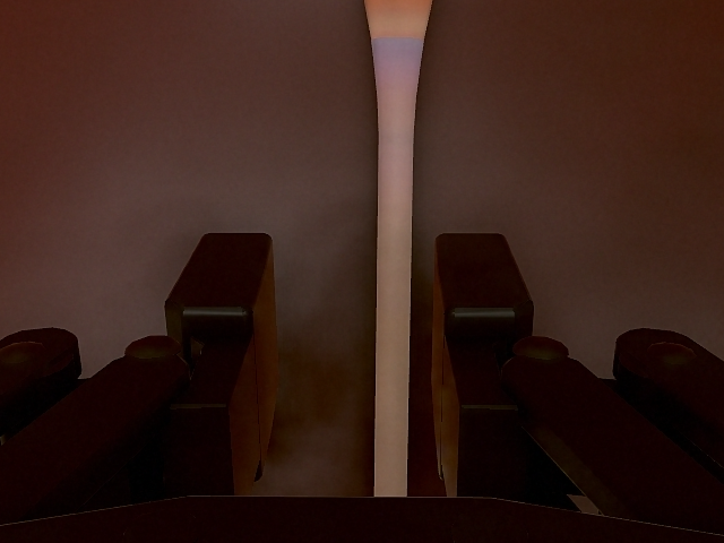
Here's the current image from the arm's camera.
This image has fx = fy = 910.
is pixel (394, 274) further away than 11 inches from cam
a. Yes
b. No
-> b.
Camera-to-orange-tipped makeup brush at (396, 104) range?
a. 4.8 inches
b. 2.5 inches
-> a.
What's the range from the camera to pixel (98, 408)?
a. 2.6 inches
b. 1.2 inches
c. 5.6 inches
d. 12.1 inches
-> a.
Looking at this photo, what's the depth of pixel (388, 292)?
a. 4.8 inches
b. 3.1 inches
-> a.
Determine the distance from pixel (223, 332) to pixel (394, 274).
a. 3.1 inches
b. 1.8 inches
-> b.
